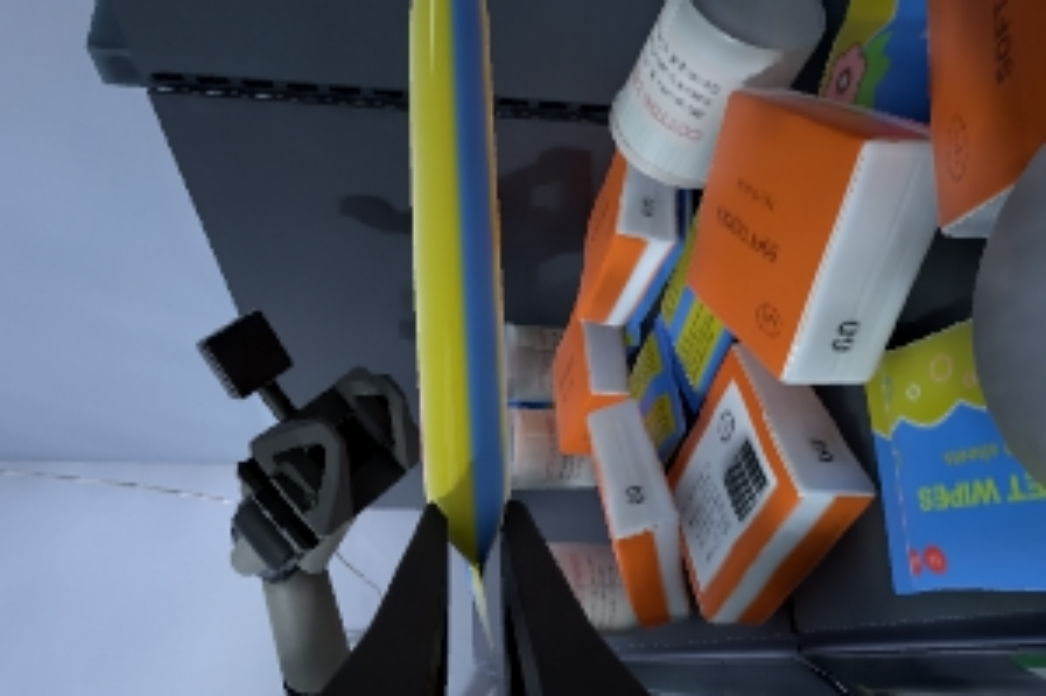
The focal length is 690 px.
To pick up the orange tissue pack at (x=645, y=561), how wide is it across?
3.5 centimetres.
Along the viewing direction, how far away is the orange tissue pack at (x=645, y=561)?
37.8 centimetres.
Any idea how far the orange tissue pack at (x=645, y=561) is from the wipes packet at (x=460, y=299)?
30.8 centimetres.
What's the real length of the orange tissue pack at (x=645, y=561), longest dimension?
13.5 centimetres.
